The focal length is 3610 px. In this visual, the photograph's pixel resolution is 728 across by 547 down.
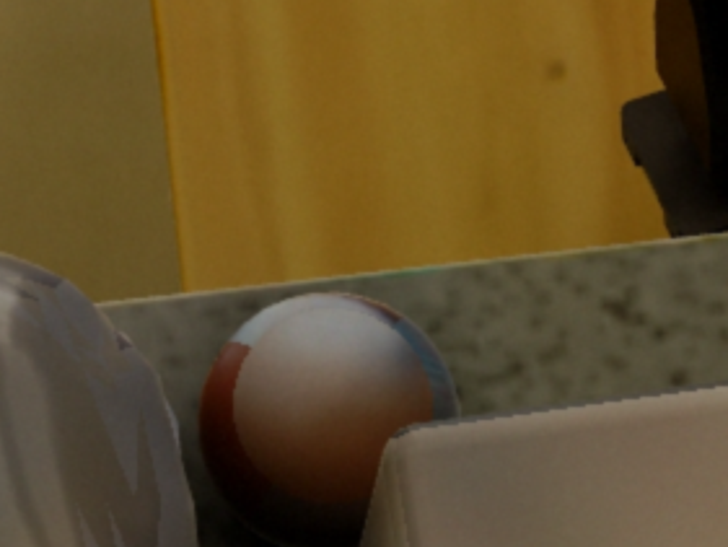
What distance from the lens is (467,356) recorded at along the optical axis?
92.4 cm

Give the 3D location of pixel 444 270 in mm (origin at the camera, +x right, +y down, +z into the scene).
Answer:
(21, -1, 929)

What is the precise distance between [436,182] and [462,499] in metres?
0.667

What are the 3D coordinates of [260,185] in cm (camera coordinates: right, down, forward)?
(-3.9, -3.3, 136.9)

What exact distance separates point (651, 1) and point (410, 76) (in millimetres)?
98

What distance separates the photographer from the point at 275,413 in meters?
0.858

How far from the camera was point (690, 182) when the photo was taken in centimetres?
124.6

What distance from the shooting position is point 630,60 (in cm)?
138.7

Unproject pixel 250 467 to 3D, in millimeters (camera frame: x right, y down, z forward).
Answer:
(-27, 47, 863)

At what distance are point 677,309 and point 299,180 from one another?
45.5cm

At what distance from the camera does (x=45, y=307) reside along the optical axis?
776 mm

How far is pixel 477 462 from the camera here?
712 millimetres

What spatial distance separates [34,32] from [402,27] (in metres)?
0.565

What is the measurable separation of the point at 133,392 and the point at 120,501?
0.027 metres

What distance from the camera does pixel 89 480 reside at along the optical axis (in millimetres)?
764

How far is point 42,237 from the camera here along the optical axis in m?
1.890

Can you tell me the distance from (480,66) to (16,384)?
2.105 ft

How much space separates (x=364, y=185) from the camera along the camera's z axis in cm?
137.1
